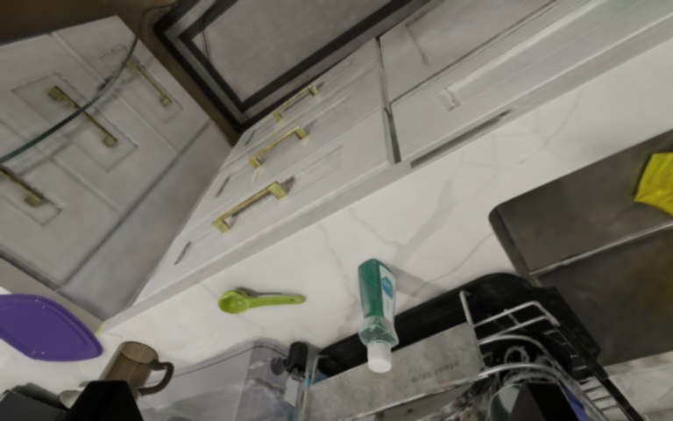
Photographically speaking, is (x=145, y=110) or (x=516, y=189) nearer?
(x=516, y=189)

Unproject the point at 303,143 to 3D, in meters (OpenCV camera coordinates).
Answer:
(-0.065, -0.134, 0.703)

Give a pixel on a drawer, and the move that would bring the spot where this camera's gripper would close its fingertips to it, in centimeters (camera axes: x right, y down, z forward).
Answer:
(141, 74), offset (-54.1, -42.0, 89.2)

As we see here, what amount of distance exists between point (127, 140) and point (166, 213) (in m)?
0.20

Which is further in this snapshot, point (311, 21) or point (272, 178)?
point (311, 21)

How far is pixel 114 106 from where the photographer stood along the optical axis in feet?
2.86

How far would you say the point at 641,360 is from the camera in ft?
1.78

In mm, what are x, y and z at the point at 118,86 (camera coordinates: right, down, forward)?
(-567, -323, 918)

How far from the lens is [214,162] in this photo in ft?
3.70

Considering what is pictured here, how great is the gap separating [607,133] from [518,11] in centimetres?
29.4

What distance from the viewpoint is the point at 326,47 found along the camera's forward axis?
1.17 metres

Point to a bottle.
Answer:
(383, 301)

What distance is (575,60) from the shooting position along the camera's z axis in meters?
0.35

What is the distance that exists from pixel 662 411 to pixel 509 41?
662 mm

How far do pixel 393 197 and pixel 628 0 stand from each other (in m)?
0.34

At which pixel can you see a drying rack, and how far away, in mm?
(434, 346), 401 mm

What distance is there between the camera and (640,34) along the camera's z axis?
0.30m

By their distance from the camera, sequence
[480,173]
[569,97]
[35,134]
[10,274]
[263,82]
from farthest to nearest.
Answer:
[263,82]
[35,134]
[10,274]
[480,173]
[569,97]

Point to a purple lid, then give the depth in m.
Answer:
(23, 313), 0.553 m

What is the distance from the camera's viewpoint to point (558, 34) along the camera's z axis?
0.43 m

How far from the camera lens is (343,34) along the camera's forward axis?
114.0 cm
